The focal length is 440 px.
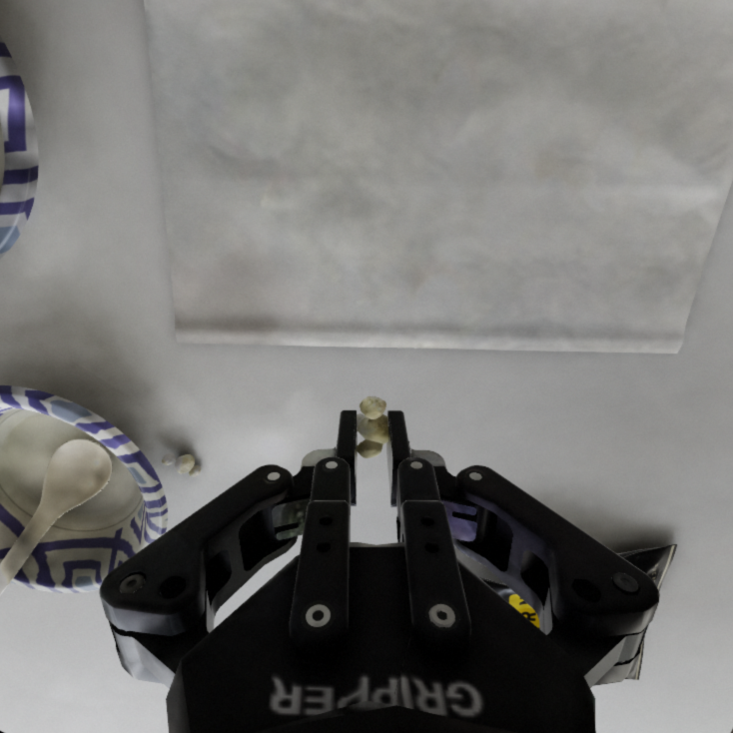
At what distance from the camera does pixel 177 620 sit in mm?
97

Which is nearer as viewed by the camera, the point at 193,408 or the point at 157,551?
the point at 157,551

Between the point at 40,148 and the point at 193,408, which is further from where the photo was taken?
the point at 193,408

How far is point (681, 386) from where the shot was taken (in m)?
0.268

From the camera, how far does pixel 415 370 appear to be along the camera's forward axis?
262 millimetres

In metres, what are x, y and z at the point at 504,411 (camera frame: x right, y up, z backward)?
(0.087, -0.028, -0.274)

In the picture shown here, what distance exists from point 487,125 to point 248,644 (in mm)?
225

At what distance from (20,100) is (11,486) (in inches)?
9.54

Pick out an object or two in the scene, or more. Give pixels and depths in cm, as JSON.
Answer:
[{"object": "spoon", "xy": [65, 479], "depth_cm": 28.0}]

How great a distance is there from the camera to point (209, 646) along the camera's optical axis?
0.091 meters

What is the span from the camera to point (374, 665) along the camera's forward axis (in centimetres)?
8.7

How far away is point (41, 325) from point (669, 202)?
349 mm

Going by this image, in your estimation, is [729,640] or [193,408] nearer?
[193,408]

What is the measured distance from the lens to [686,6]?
7.50 inches

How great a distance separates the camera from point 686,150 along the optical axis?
213 millimetres

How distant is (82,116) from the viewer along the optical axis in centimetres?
20.7

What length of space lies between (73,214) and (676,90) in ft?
0.994

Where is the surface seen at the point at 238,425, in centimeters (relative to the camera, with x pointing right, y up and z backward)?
(-8.1, -3.8, -27.7)
